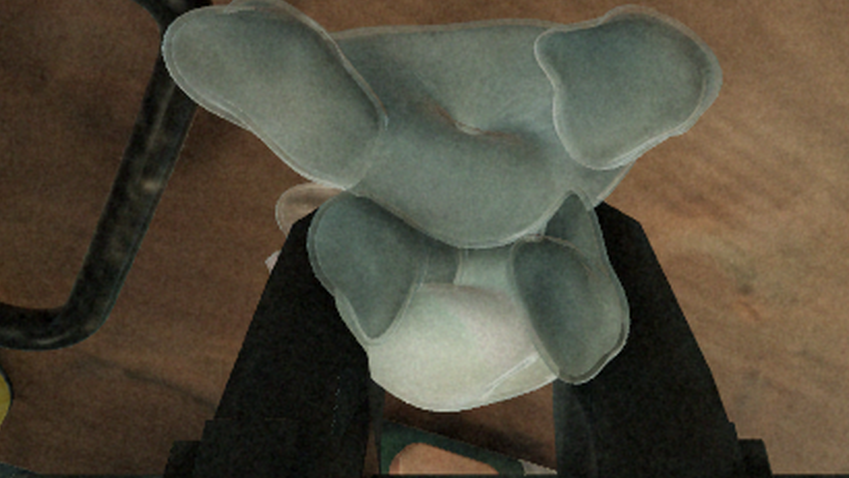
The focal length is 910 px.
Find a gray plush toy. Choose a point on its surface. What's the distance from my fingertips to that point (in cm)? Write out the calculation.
Where the fingertips would meet: at (466, 237), depth ≈ 13.1 cm
Gray plush toy: at (448, 158), depth ≈ 10.0 cm
Forward = object depth − fingertip depth = 10.0 − 13.1 = -3.1 cm
Right of the fingertips ≈ -0.2 cm
Down from the fingertips ≈ -1.3 cm
Straight-line distance = √(forward² + right² + down²) = √((-3.1)² + (-0.2)² + (-1.3)²) = 3.4 cm
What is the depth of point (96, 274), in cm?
15.9
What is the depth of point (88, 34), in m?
0.18
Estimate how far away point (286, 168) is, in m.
0.20
